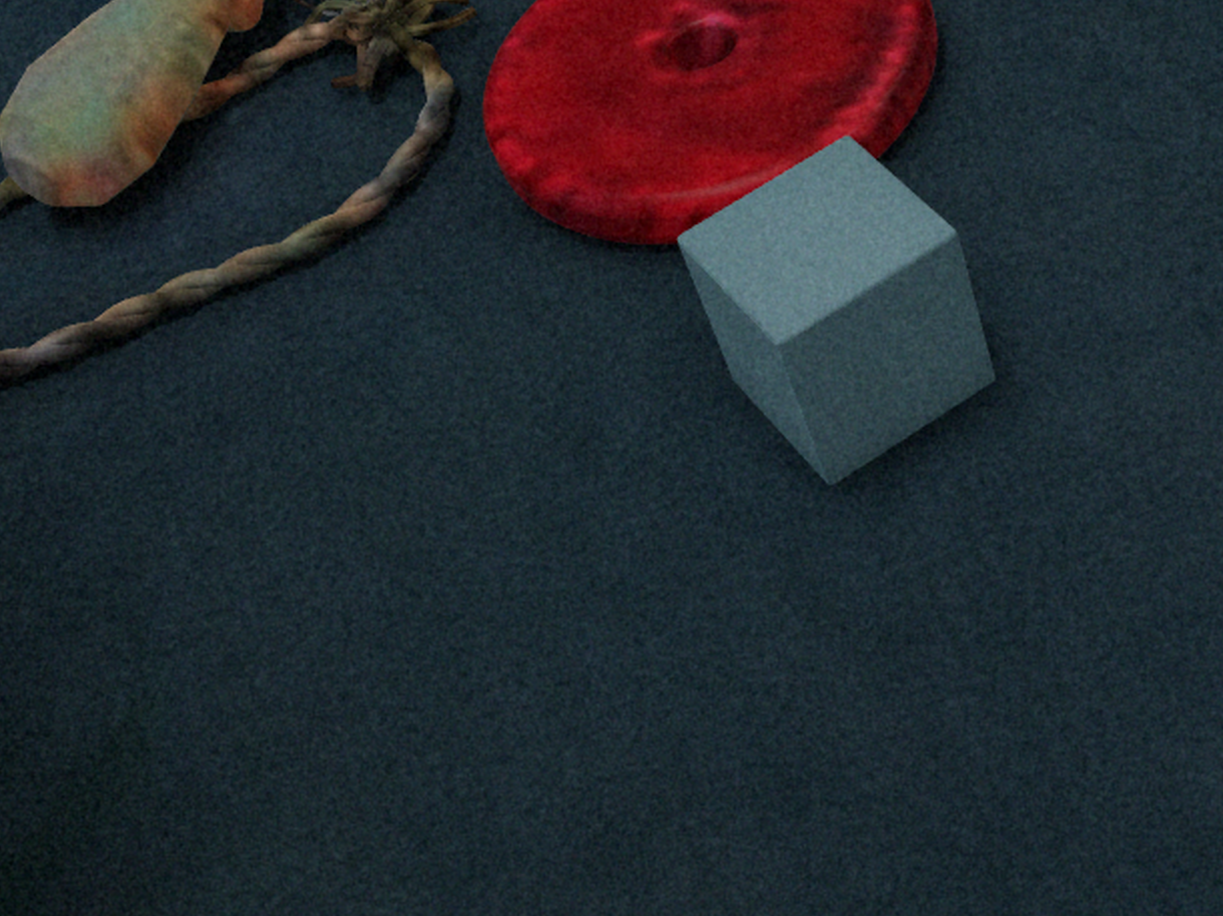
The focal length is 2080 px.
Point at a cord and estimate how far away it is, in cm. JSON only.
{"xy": [371, 13], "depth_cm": 46.7}
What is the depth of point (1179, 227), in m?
0.386
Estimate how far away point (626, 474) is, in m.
0.375
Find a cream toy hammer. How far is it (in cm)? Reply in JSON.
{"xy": [121, 73], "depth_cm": 44.3}
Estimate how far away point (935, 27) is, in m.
0.427
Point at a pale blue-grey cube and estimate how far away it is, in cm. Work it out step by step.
Position in the image: (889, 341)
Opposite edges: (769, 180), (919, 428)
Size in the image = √((919 - 769)² + (428 - 180)²) = 290 px
True size ≈ 5.0 cm
Distance from the camera = focal length × true size / size in the image = 2080 × 5.0 / 290 = 35.9 cm
